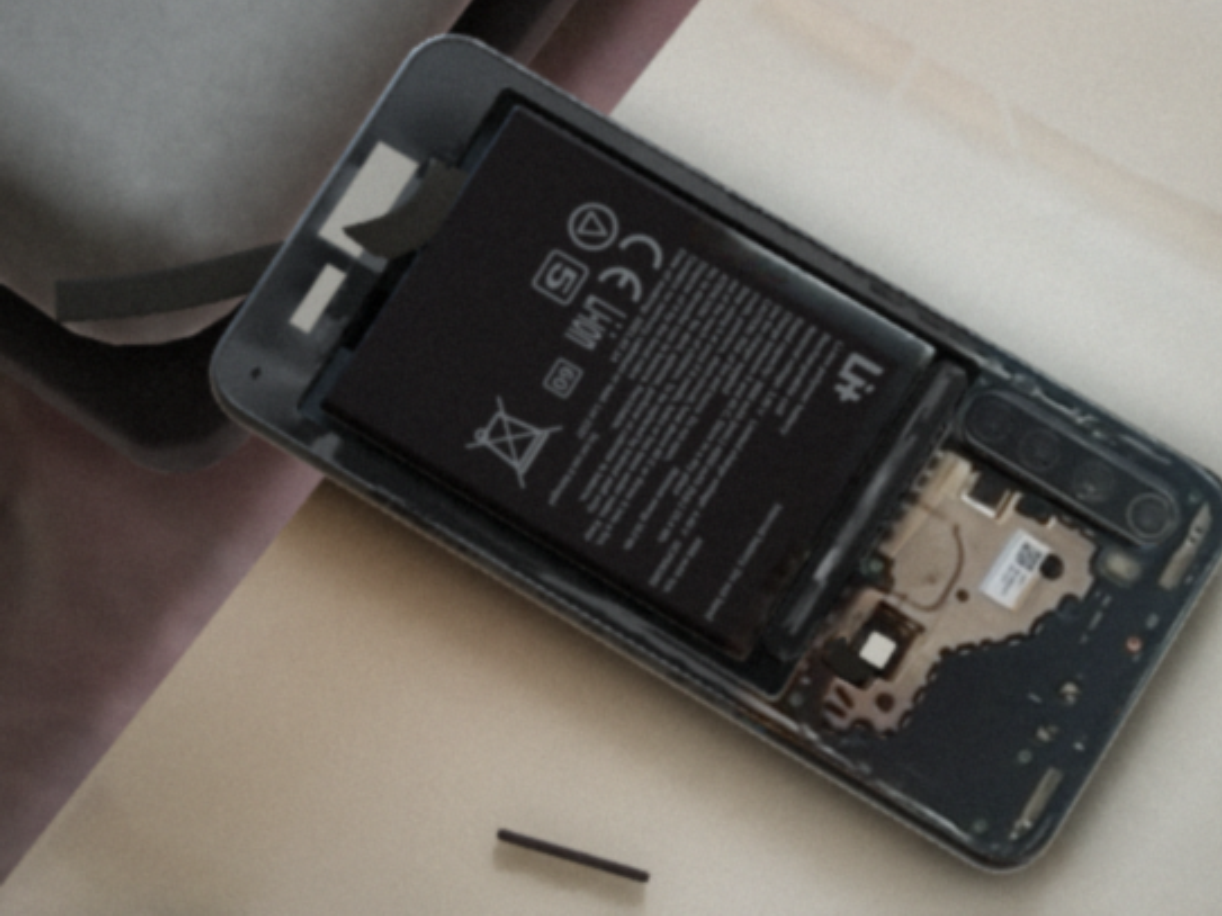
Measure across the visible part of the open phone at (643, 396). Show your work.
True span ≈ 6.1 cm
Edge pixels: (552, 549), (741, 234)
Span in the image = sqrt((741 - 552)^2 + (549 - 234)^2) = 367 px
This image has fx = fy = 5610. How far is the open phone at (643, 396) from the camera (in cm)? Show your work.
Distance = focal length * true span / span in the image = 5610 * 6.1 / 367 = 93.2 cm
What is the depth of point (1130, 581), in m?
0.899
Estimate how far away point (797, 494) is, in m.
0.902
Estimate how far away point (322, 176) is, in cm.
150.6
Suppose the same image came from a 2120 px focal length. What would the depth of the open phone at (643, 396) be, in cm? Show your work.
Distance = focal length * true span / span in the image = 2120 * 6.1 / 367 = 35.2 cm
